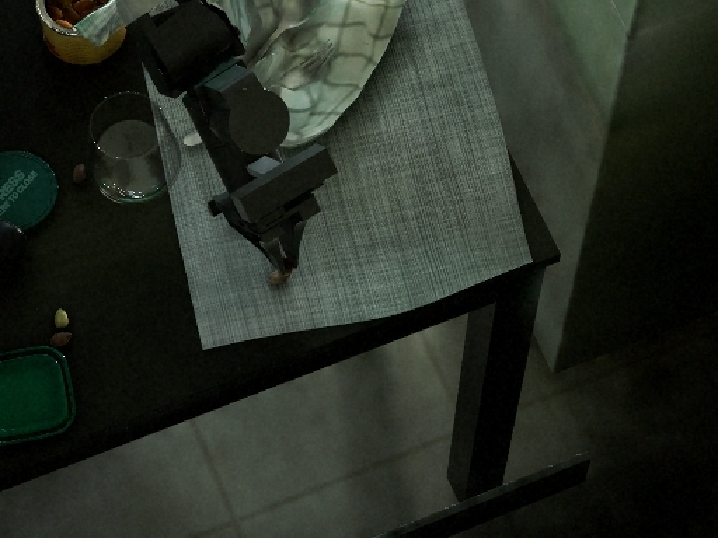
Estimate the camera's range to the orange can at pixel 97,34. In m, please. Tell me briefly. 2.32 m or so.
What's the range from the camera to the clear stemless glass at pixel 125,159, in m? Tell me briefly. Roughly 2.23 m from the viewpoint.
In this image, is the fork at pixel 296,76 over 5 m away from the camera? no
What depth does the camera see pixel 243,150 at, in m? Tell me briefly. About 2.07 m from the camera.
